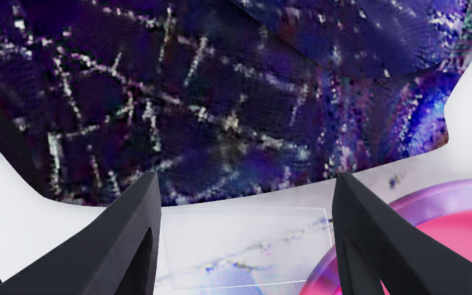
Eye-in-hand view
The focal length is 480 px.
Q1. Along the approach direction, how far is the transparent rectangular sheet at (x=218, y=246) past the fingertips? Reply in plain English.
A1. 0.070 metres from the fingertips.

Q2. How far does the TCP still need to travel forward to reach the level of pixel (x=418, y=128)? Reply in plain English.
A2. Roughly 0.092 metres ahead of the tips.

Q3. In this picture, the transparent rectangular sheet is left of the gripper or right? Reply in plain English.
A3. Hmm, left.

